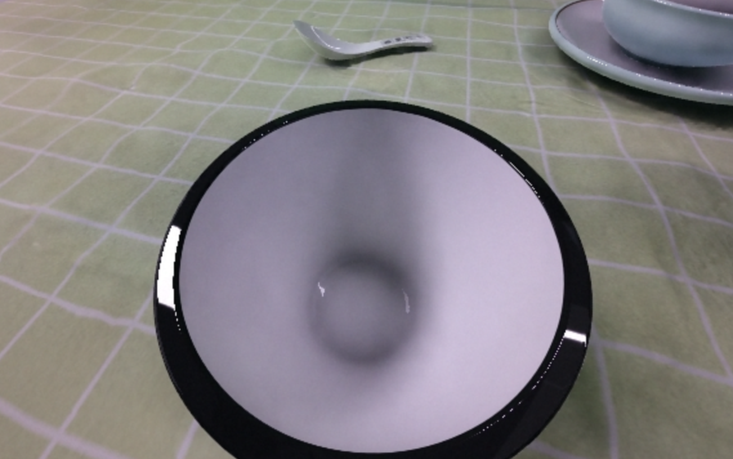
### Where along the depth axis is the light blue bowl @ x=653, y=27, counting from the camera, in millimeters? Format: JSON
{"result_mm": 179}

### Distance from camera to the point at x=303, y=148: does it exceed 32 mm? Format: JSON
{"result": true}

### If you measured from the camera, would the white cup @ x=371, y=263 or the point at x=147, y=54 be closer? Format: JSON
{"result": "white cup @ x=371, y=263"}

